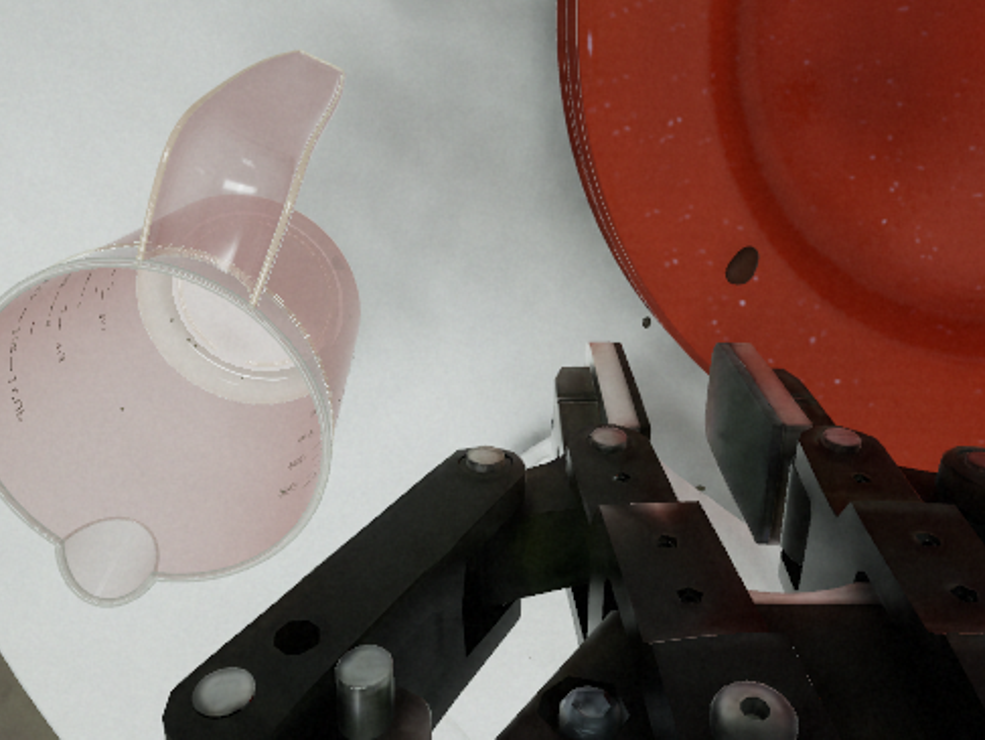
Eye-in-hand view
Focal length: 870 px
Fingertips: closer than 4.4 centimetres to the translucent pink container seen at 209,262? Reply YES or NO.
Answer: NO
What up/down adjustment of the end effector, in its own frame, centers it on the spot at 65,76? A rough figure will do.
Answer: 5 centimetres up
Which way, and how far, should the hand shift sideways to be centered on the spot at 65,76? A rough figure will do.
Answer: 15 centimetres to the left
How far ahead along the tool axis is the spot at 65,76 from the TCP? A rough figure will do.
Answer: 10 centimetres
